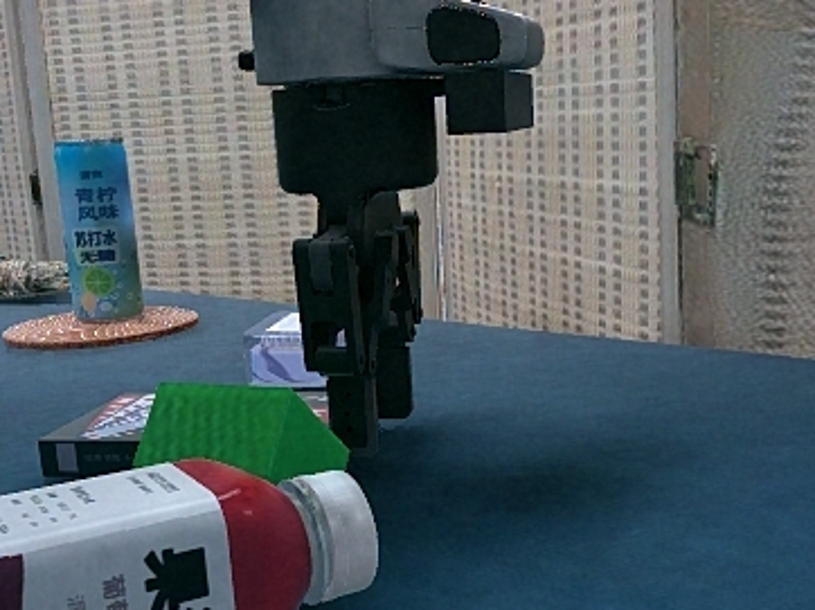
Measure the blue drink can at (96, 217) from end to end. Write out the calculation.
True size ≈ 14.6 cm
Edge pixels: (88, 140), (109, 323)
Size in the image = √((109 - 88)² + (323 - 140)²) = 184 px
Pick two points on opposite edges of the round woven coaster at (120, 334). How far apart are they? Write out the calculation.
True size ≈ 15.2 cm
Edge pixels: (2, 337), (197, 320)
Size in the image = √((197 - 2)² + (337 - 320)²) = 196 px
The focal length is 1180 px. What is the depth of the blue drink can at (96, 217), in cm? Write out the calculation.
Distance from the camera = focal length · true size / size in the image = 1180 · 14.6 / 184 = 93.6 cm
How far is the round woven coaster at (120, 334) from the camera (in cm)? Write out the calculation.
Distance from the camera = focal length · true size / size in the image = 1180 · 15.2 / 196 = 91.5 cm
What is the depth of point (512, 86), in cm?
50.9
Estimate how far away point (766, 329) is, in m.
0.807
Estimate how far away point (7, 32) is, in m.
1.379
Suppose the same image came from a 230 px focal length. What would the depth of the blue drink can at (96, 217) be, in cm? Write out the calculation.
Distance from the camera = focal length · true size / size in the image = 230 · 14.6 / 184 = 18.2 cm
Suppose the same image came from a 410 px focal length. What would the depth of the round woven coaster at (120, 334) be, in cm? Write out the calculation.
Distance from the camera = focal length · true size / size in the image = 410 · 15.2 / 196 = 31.8 cm
